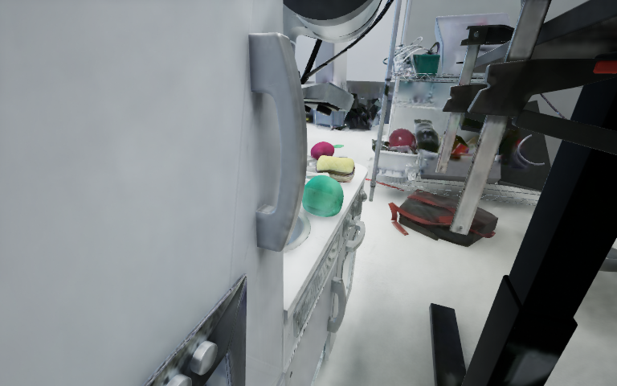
Q: distance from the spot at (145, 318) to the green plushy at (328, 195), in centimetres? Digits only.
A: 32.7
Q: Camera distance of the cabinet door at (314, 337), in centimetres? Digits only.
A: 41.1
Q: How distant is the spot at (594, 223) from the cabinet door at (314, 337), in centimetres? Digits only.
A: 37.0
Q: what is distance of the spot at (594, 223) to the camera
(Unit: centimetres) Digits only.
A: 26.9
Q: Report the depth value at the spot at (94, 285). (Unit: centimetres) Digits only.
A: 8.0
Q: What is the distance between the camera and the green plushy at (328, 195), in centimetres? Digits only.
A: 41.0
Q: Is the spot at (165, 133) at a shallower depth than the spot at (597, 39)? Write 1 for yes and 0 for no.
A: 1
